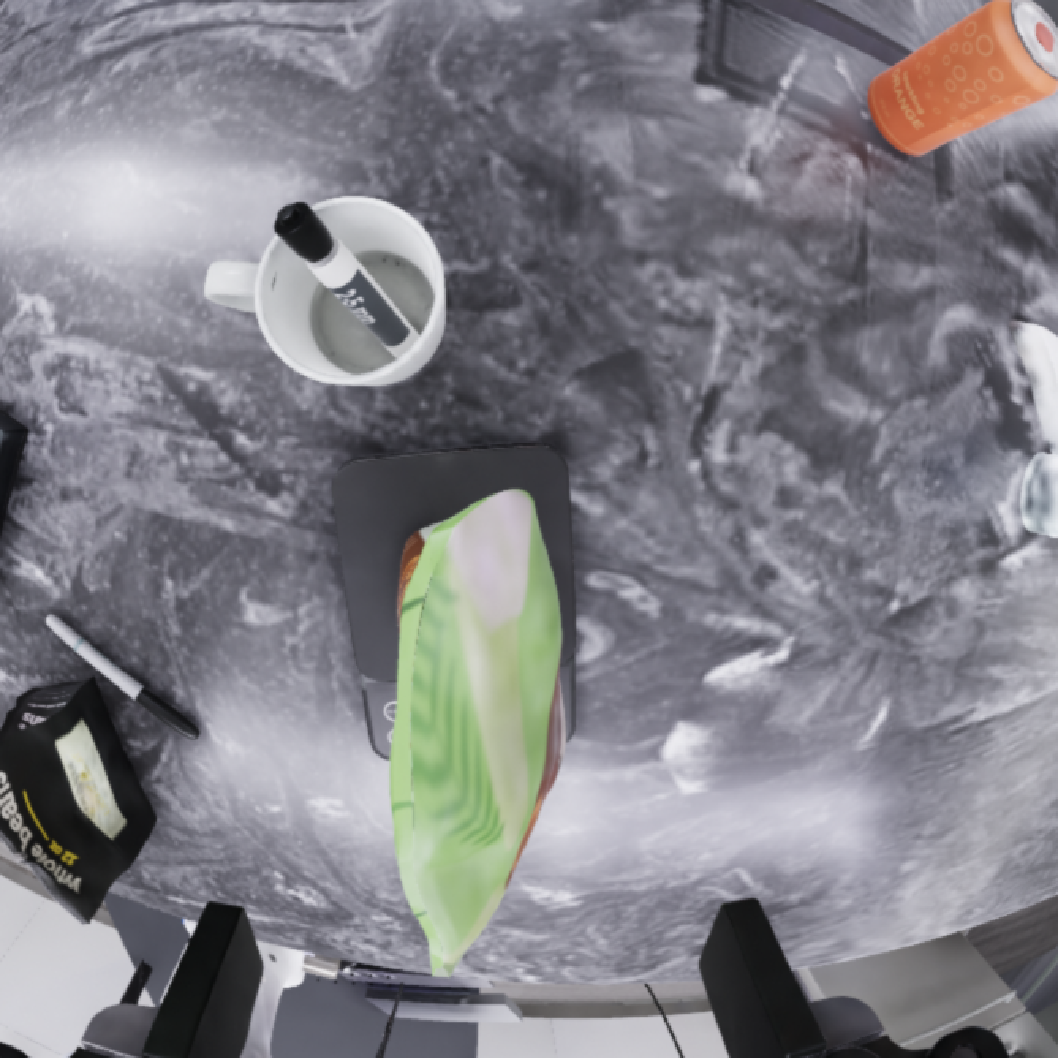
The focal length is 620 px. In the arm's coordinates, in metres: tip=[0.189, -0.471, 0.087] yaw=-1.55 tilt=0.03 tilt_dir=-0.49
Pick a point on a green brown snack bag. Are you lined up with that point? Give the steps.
Green brown snack bag: pixel (489, 785)
Going straight down, the gripper lands at: (477, 791)
Error right in the picture ~ 0.003 m
Error up in the picture ~ 0.000 m
Picture right, in the arm's axes = (cos(yaw), sin(yaw)) = (cos(-1.55), sin(-1.55)) = (0.021, -1.000)
Picture up, in the arm's axes = (-sin(yaw), cos(yaw)) = (1.000, 0.021)
Move = error right * picture right + error up * picture up = 0.003 * (0.021, -1.000) + 0.000 * (1.000, 0.021) = (0.000, -0.003) m
Target = tip + move = (0.189, -0.471) + (0.000, -0.003) = (0.189, -0.474) m
Distance to move = sqrt(0.000**2 + (-0.003)**2) = 0.003 m
Lined up (within 0.02 m)? 0.003 < 0.02, so yes
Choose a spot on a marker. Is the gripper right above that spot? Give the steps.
Marker: pixel (340, 271)
Going straight down, the gripper lands at: (477, 791)
Error right in the picture ~ -0.055 m
Error up in the picture ~ 0.153 m
Picture right, in the arm's axes = (cos(yaw), sin(yaw)) = (cos(-1.55), sin(-1.55)) = (0.021, -1.000)
Picture up, in the arm's axes = (-sin(yaw), cos(yaw)) = (1.000, 0.021)
Move = error right * picture right + error up * picture up = -0.055 * (0.021, -1.000) + 0.153 * (1.000, 0.021) = (0.152, 0.058) m
Target = tip + move = (0.189, -0.471) + (0.152, 0.058) = (0.341, -0.413) m
Distance to move = sqrt(0.152**2 + 0.058**2) = 0.163 m
Lined up (within 0.02 m)? 0.163 >= 0.02, so no
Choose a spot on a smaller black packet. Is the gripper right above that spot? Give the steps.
Smaller black packet: pixel (67, 758)
Going straight down, the gripper lands at: (477, 791)
Error right in the picture ~ -0.255 m
Error up in the picture ~ -0.121 m (measured in the arm's xy plane; from this camera angle, the point appears above the landing spot)
Picture right, in the arm's axes = (cos(yaw), sin(yaw)) = (cos(-1.55), sin(-1.55)) = (0.021, -1.000)
Picture up, in the arm's axes = (-sin(yaw), cos(yaw)) = (1.000, 0.021)
Move = error right * picture right + error up * picture up = -0.255 * (0.021, -1.000) + (-0.121) * (1.000, 0.021) = (-0.126, 0.252) m
Target = tip + move = (0.189, -0.471) + (-0.126, 0.252) = (0.063, -0.219) m
Distance to move = sqrt((-0.126)**2 + 0.252**2) = 0.282 m
Lined up (within 0.02 m)? 0.282 >= 0.02, so no
